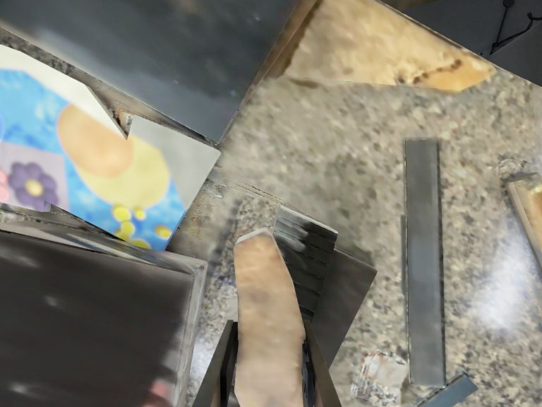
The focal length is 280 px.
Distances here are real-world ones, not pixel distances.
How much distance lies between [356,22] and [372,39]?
25 millimetres

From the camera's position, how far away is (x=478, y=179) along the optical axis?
292 mm

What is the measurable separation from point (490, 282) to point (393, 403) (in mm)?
166

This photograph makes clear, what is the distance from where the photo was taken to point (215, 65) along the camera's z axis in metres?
0.283

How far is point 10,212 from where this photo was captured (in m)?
0.304

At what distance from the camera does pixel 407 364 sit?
298mm

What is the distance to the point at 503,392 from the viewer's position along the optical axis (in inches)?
11.68

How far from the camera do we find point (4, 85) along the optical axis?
0.290 metres

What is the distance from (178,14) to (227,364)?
1.038 feet

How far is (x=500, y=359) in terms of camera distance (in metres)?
0.296

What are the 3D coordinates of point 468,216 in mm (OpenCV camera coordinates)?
(208, 14, 293)

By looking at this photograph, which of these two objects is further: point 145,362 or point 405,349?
point 405,349

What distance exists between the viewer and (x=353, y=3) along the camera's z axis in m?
0.289

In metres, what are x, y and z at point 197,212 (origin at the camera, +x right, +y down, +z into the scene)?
(-0.080, 0.010, 0.299)

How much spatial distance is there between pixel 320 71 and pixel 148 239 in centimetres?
25.3

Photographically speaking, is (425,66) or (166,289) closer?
(166,289)
